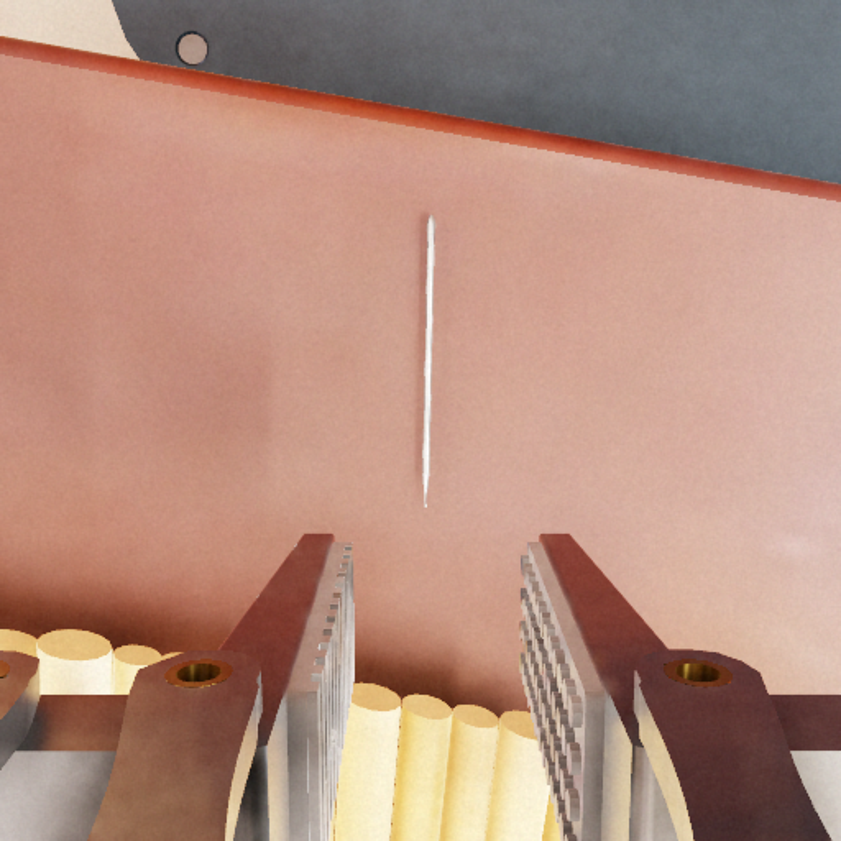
From the fingertips, the distance to the thin white rod comes to 3 inches.
From the end effector fingertips to the point at (342, 184) it is 4 inches.
The Euclidean distance from the gripper fingertips to the point at (357, 312) is 3 inches.
Viewed through the wrist-mounted camera, the point at (199, 404) is displaced vertically from the gripper's boresight by 1 inch up.
The left/right gap between the gripper fingers and the point at (199, 404) measures 2 inches to the left.
Only counting the approach direction, the point at (199, 404) is forward of the fingertip plane by 2 inches.
